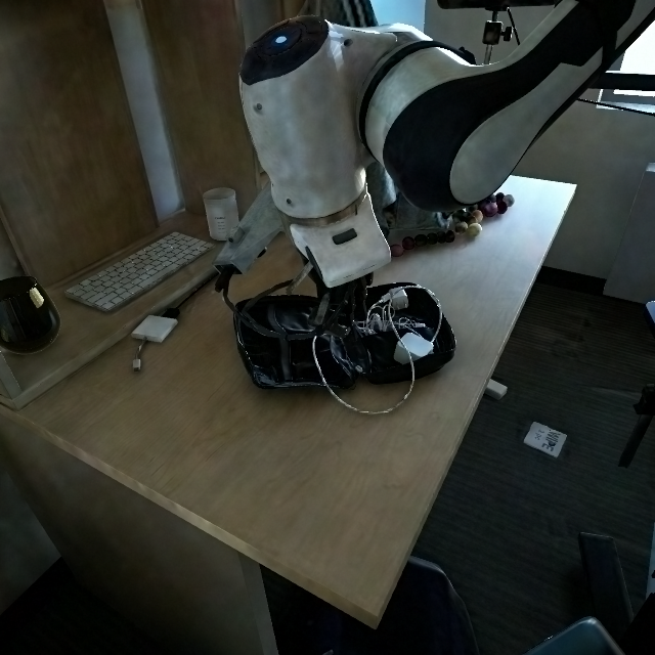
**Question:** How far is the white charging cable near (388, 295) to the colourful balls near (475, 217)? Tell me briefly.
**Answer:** I'd say 38.5 centimetres.

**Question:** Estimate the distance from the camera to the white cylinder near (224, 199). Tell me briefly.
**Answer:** Maybe 100.9 centimetres.

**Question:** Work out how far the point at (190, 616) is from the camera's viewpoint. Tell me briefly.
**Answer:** Looks like 87.3 centimetres.

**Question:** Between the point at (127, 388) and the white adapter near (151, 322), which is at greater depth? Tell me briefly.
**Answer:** The white adapter near (151, 322), by depth.

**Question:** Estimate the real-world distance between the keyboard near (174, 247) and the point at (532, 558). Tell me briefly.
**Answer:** I'd say 114.8 centimetres.

